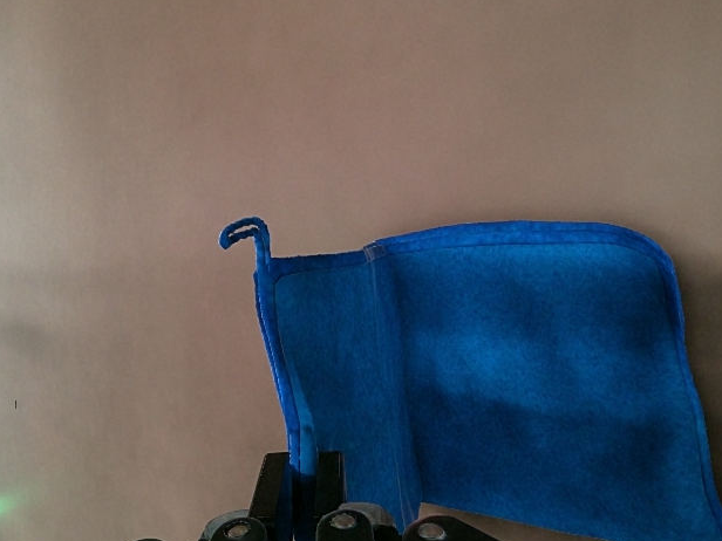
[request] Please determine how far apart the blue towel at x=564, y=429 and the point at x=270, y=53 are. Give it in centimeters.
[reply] 29.4
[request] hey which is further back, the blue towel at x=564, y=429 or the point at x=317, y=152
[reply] point at x=317, y=152
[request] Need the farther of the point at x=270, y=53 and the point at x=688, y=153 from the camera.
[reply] point at x=270, y=53
